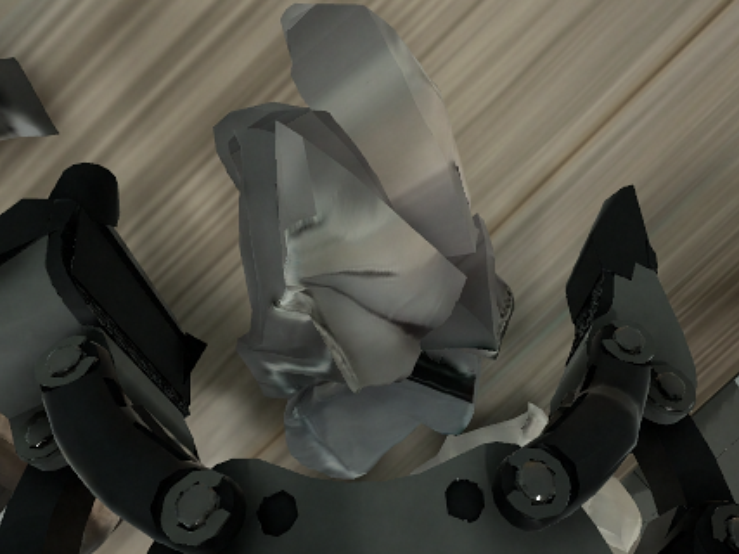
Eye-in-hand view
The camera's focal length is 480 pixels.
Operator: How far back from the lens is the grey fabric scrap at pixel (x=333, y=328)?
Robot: 10.7 cm.
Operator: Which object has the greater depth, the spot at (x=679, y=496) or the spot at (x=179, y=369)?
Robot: The spot at (x=179, y=369).
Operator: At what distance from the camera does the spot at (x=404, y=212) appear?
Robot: 12.2 cm.
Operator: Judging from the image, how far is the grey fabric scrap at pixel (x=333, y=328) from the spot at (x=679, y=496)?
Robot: 7.2 cm.
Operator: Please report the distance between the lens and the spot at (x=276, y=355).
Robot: 12.3 cm.
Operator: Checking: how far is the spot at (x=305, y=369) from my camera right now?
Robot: 12.8 cm.
